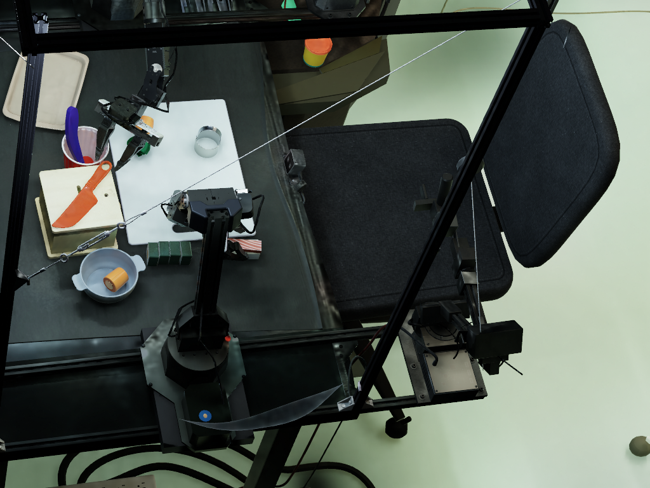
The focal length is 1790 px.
From the lens, the light blue bowl at (100, 264) is about 3.73m away.
Going straight from the point at (209, 192) to the cream box at (55, 190) covers 0.48m.
Seen from the camera, the point at (40, 50) lies at a depth of 2.41m.
From the viewpoint of this photo, the red toy knife at (84, 202) is 3.68m away.
Straight-line distance, the point at (503, 257) to the metal cookie cutter at (208, 130): 0.75m.
The distance between the camera and the metal cookie cutter at (208, 130) comes out to 3.94m.
In this image, the depth of the point at (503, 257) is roughly 4.13m.
